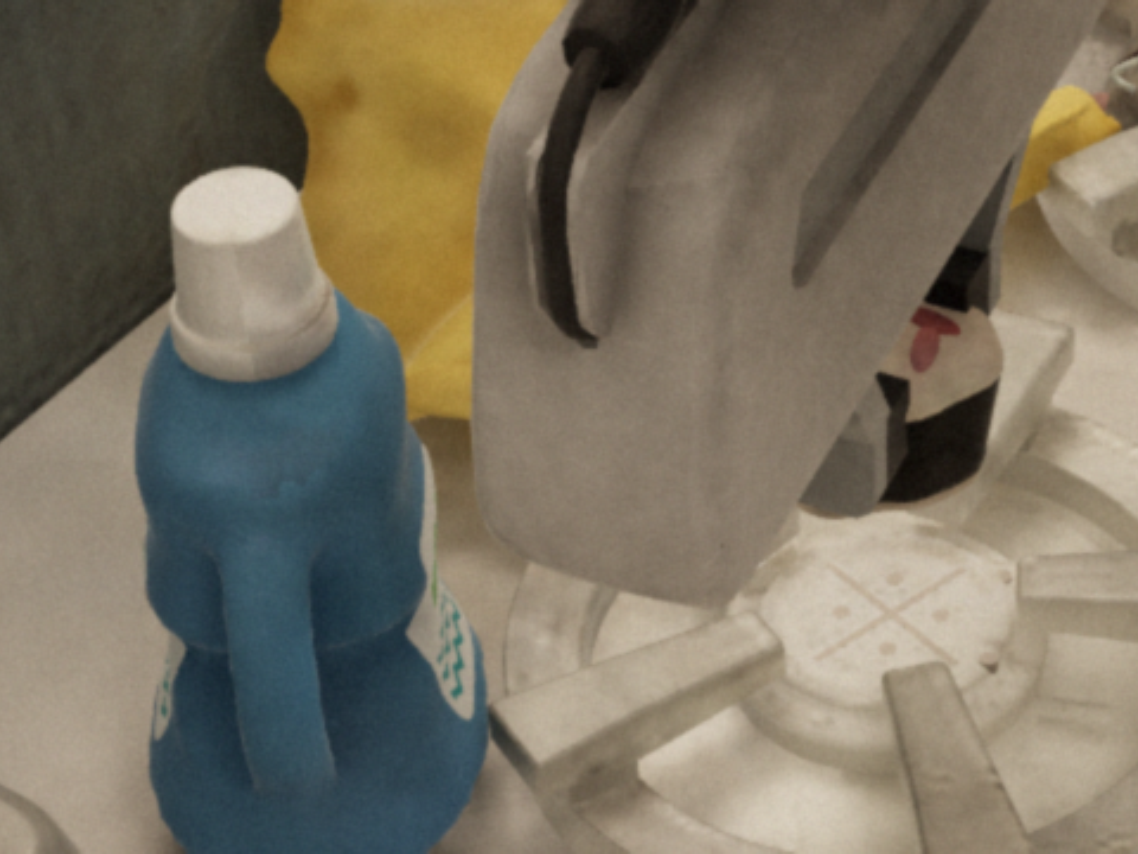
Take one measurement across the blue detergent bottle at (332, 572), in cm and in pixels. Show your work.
Actual size ≈ 4.5 cm
Edges: (144, 581), (438, 567)
Apparent size = √((438 − 144)² + (581 − 567)²) = 294 px
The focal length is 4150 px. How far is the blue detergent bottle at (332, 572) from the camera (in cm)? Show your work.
Depth = focal length × actual size ÷ apparent size = 4150 × 4.5 ÷ 294 = 63.5 cm
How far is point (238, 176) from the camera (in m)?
0.613
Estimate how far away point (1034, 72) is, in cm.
61.2
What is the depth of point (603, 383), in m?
0.525
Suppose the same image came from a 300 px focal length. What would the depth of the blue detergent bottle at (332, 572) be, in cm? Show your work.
Depth = focal length × actual size ÷ apparent size = 300 × 4.5 ÷ 294 = 4.6 cm
